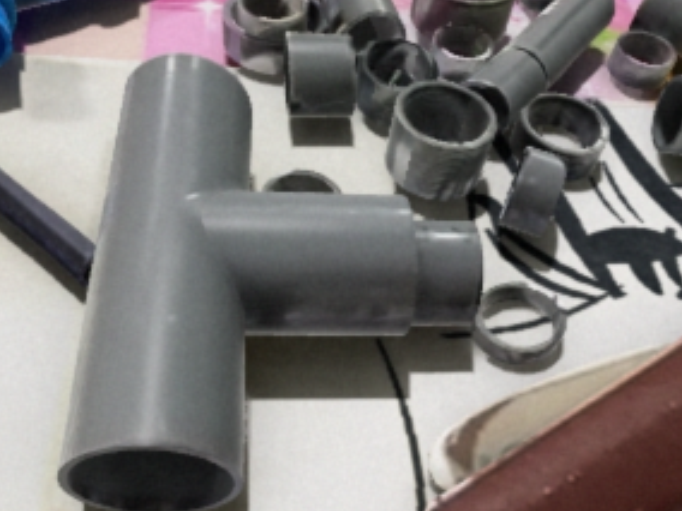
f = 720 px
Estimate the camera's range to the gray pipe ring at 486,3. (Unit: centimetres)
around 25.4 centimetres
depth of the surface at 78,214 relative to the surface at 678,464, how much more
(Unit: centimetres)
around 4.6 centimetres
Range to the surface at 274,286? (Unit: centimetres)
around 15.6 centimetres
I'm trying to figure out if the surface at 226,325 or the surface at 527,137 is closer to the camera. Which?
the surface at 226,325
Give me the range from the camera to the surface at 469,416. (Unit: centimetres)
around 16.5 centimetres
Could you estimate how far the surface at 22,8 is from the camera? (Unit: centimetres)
around 24.7 centimetres
